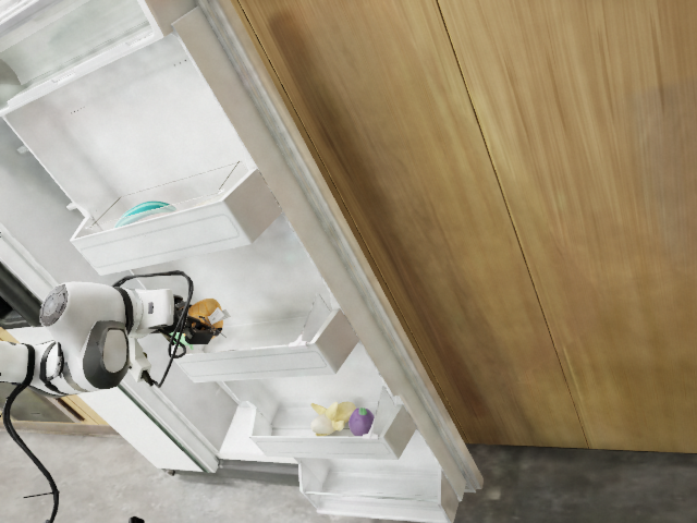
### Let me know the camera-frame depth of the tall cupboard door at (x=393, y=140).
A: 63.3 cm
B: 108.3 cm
B

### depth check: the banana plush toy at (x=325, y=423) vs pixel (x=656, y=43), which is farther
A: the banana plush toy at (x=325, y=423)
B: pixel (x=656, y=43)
A

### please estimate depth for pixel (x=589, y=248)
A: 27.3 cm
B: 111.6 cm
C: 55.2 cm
B

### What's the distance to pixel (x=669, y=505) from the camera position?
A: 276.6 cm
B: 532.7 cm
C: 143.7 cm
C

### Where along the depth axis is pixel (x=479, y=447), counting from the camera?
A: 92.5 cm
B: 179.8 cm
B

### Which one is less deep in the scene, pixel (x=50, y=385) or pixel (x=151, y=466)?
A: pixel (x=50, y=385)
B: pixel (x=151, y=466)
A

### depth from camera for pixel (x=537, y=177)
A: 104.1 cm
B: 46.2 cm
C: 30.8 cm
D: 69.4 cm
A

